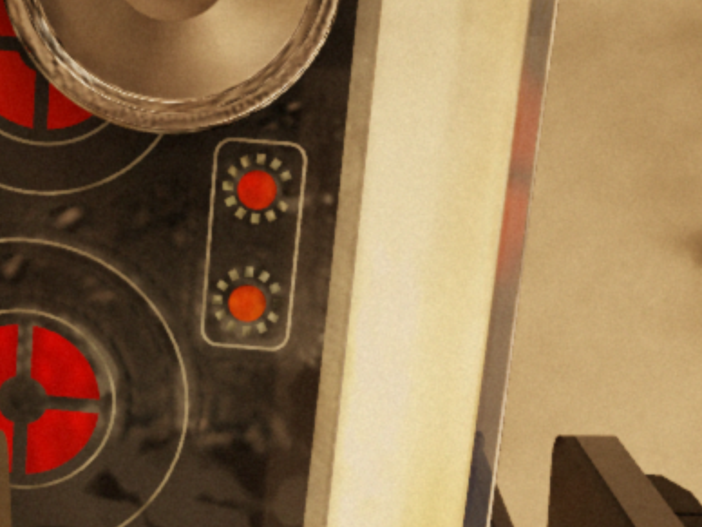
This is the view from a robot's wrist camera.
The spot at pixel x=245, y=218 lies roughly 0.235 m from the fingertips.
